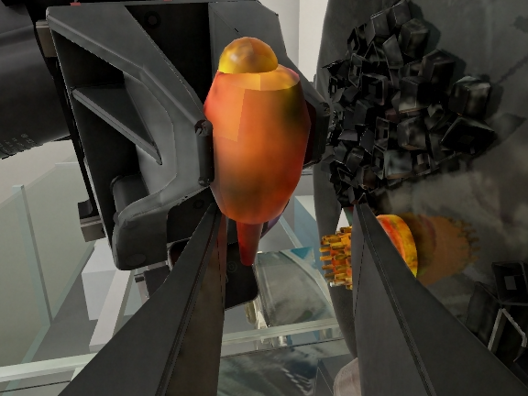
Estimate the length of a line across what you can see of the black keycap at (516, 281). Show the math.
True size ≈ 1.8 cm
Endpoints: (512, 260), (521, 305)
Size in pixels = √((521 - 512)² + (305 - 260)²) = 46 px
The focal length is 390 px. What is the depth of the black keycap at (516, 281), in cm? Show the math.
Distance from the camera = focal length · true size / size in pixels = 390 · 1.8 / 46 = 15.3 cm
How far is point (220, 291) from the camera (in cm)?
8.9
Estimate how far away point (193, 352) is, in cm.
6.7
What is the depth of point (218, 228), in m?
0.09
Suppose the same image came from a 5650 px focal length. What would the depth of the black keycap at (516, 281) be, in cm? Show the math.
Distance from the camera = focal length · true size / size in pixels = 5650 · 1.8 / 46 = 221.1 cm
